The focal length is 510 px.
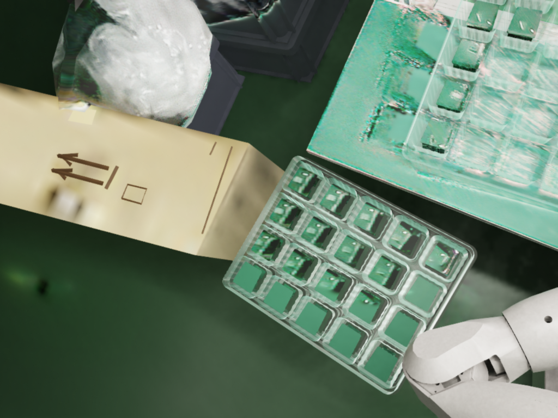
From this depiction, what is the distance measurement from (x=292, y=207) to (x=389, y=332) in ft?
1.185

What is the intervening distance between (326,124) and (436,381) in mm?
653

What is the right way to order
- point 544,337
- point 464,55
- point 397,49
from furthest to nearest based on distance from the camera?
point 397,49 > point 464,55 > point 544,337

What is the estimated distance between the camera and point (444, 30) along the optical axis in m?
1.160

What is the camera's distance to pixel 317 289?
1182 millimetres

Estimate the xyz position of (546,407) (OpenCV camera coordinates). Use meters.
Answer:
(0.321, 0.239, 0.614)

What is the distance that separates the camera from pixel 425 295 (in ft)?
3.650

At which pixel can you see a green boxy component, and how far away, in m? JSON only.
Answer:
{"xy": [249, 282], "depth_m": 1.232}

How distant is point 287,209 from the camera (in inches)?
48.50

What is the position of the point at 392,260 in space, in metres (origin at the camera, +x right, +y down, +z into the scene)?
(0.253, 0.116, 1.144)

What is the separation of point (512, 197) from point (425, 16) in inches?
18.13

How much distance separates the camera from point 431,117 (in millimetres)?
1078

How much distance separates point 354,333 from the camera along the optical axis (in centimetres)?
114.3

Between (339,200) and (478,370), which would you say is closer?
(478,370)

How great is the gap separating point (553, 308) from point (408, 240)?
1.410 feet

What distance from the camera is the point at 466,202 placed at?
1090 millimetres

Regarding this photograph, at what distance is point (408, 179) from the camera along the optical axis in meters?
1.132
